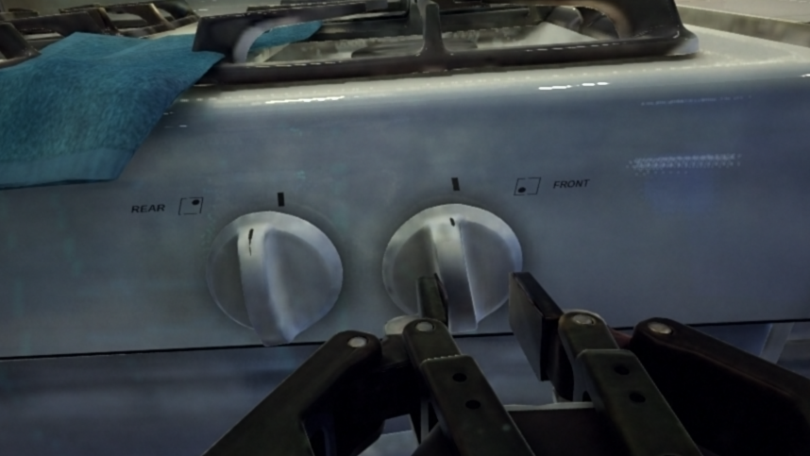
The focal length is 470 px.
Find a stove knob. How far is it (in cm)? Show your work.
Pixel: (282, 264)
Opposite edges: (221, 230), (325, 315)
Apparent size = √((325 − 221)² + (315 − 230)²) = 134 px
Physical size ≈ 5.5 cm
Distance from the camera = focal length × physical size ÷ apparent size = 470 × 5.5 ÷ 134 = 19.3 cm
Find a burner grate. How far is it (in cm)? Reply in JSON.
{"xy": [607, 21], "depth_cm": 30.2}
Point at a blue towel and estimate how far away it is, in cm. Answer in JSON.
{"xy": [80, 111], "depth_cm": 16.4}
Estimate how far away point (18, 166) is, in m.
0.164
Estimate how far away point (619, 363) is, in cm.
9.8
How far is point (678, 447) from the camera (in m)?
0.076
